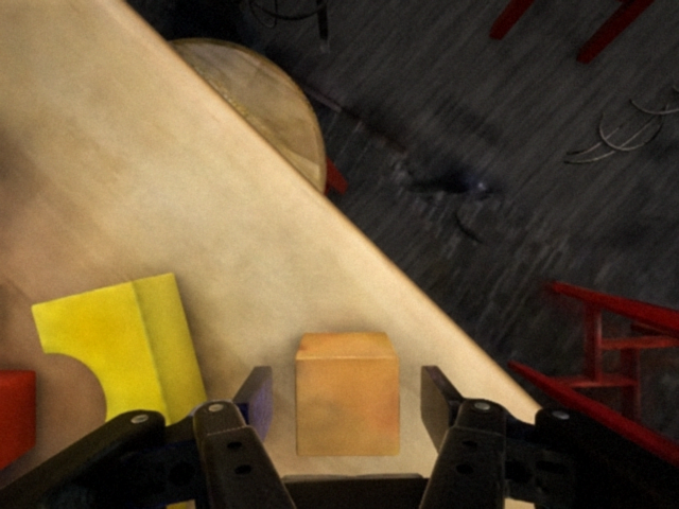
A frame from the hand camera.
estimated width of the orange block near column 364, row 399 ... 4 centimetres
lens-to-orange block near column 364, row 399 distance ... 13 centimetres
